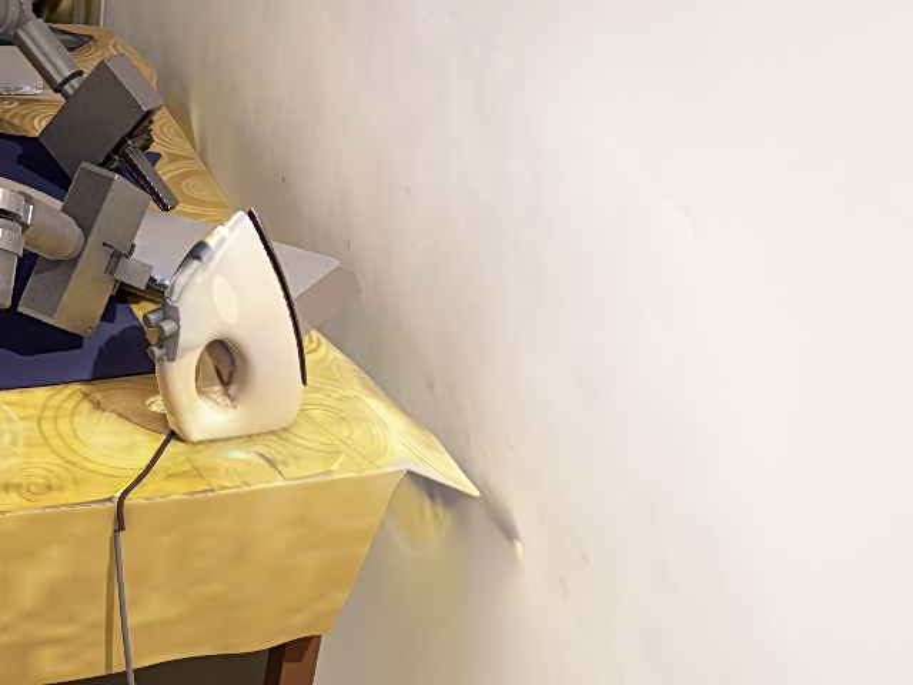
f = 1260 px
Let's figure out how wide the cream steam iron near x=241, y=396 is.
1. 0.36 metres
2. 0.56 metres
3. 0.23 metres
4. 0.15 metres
4
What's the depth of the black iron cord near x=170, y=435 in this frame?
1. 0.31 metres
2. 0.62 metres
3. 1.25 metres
3
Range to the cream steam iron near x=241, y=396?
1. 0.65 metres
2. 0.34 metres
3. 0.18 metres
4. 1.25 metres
4
